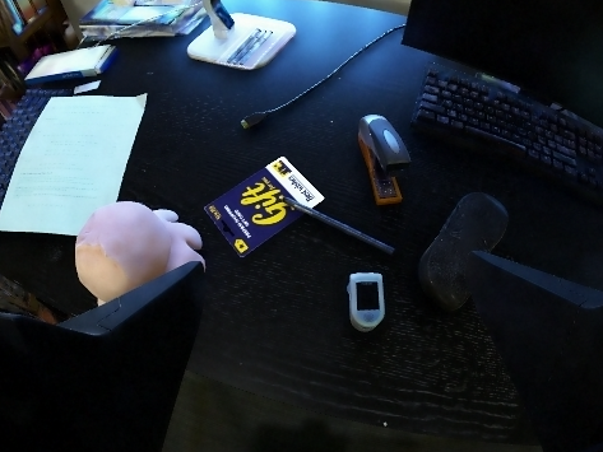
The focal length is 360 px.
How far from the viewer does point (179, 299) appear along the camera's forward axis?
9.0cm

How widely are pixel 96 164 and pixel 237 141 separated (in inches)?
9.28

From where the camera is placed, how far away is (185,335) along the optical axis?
0.09 m

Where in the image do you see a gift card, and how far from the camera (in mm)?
(247, 220), 452 mm

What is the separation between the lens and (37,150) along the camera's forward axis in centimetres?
49.0

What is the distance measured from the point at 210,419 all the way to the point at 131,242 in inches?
34.66

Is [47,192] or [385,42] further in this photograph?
[385,42]

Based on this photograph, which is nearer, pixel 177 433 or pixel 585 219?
pixel 585 219

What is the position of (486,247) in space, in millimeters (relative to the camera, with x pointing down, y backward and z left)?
(25, -380, -218)

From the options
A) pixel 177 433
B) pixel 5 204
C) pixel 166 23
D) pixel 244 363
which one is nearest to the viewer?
pixel 244 363

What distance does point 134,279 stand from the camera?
0.32 metres

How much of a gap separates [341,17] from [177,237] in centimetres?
59.3

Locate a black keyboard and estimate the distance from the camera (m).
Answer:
[446,108], 0.503 m

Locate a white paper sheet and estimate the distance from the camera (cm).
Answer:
[52,194], 46.0 cm

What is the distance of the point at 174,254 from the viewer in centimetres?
37.8

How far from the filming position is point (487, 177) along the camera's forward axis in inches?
18.86

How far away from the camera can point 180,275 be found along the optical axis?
0.309 feet

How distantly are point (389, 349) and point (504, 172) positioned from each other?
328 millimetres

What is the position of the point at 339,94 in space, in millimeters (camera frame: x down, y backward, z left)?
(-217, -559, -62)

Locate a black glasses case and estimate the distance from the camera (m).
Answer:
[439,279], 0.363 m

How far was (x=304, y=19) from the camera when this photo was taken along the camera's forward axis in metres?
0.68
